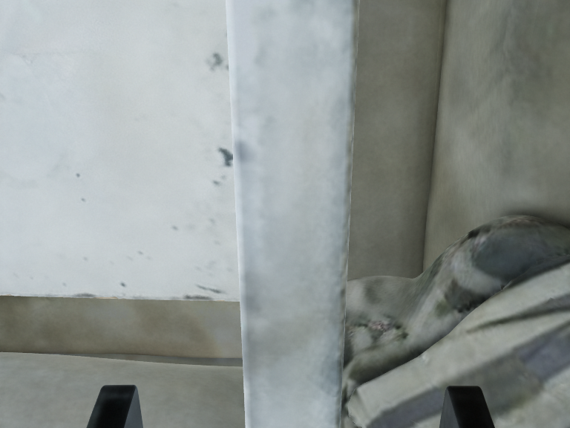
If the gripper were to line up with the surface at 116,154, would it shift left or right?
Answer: Left.
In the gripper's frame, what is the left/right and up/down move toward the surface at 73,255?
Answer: 134mm to the left, 117mm down.
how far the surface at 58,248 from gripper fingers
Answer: 300mm.
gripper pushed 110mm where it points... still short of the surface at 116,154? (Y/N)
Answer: Y.
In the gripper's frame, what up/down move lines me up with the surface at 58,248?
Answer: 112mm down.
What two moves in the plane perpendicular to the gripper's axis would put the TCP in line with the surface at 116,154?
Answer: 98mm to the left, 47mm down.
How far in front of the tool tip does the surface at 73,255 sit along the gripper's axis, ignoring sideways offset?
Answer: 238mm.
